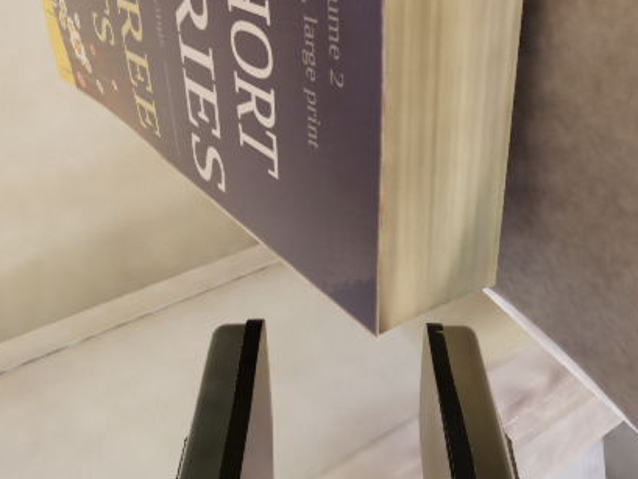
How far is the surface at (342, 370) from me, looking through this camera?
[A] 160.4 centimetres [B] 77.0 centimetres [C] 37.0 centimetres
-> [C] 37.0 centimetres
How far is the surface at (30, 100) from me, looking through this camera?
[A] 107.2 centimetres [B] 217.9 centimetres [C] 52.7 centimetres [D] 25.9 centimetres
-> [C] 52.7 centimetres
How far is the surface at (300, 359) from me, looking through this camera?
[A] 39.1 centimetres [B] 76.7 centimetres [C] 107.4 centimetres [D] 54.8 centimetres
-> [A] 39.1 centimetres
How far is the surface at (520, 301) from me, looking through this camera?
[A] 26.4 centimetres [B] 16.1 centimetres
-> [B] 16.1 centimetres
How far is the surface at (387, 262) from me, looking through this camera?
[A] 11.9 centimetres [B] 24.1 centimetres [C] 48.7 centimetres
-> [A] 11.9 centimetres
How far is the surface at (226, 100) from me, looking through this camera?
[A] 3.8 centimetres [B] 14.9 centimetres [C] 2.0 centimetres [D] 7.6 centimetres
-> [B] 14.9 centimetres
